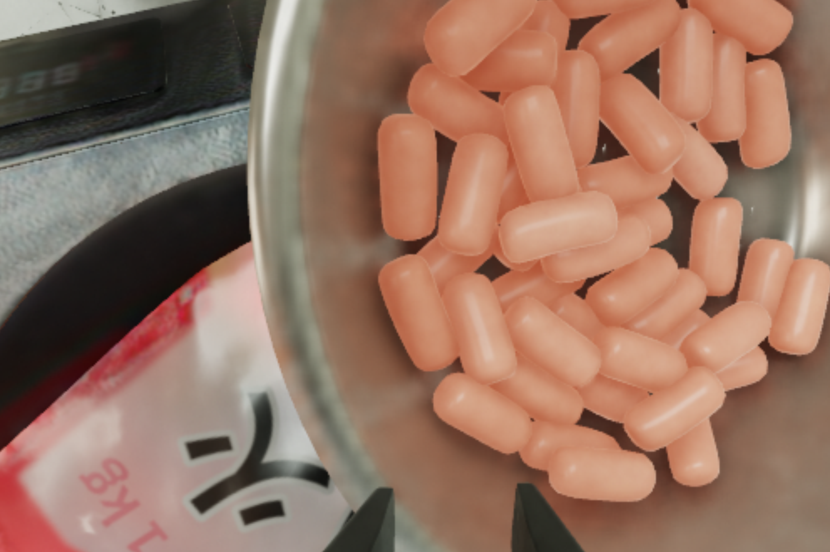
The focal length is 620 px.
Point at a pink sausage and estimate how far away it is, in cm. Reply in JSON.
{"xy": [763, 143], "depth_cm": 24.2}
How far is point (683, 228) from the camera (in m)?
0.258
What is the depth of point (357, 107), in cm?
17.3
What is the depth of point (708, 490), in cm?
23.9
